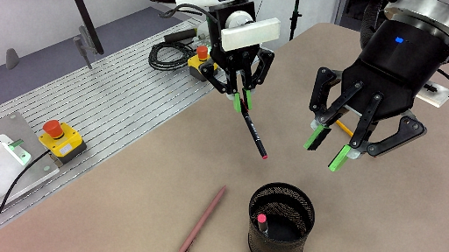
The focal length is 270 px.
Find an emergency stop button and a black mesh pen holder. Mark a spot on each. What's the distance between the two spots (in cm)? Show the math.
Emergency stop button: pixel (61, 136), depth ~ 68.8 cm
Black mesh pen holder: pixel (286, 240), depth ~ 41.2 cm
Offset across the image ~ 52.8 cm
Depth offset = 68.8 - 41.2 = 27.6 cm
Total distance = sqrt(offset across the image**2 + depth offset**2) = sqrt(52.8**2 + 27.6**2) = 59.6 cm
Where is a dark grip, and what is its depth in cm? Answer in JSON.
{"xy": [194, 33], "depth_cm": 108.2}
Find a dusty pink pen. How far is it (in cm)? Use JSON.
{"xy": [217, 199], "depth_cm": 45.8}
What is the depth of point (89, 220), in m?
0.453
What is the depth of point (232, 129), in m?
0.580
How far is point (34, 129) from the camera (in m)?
0.803
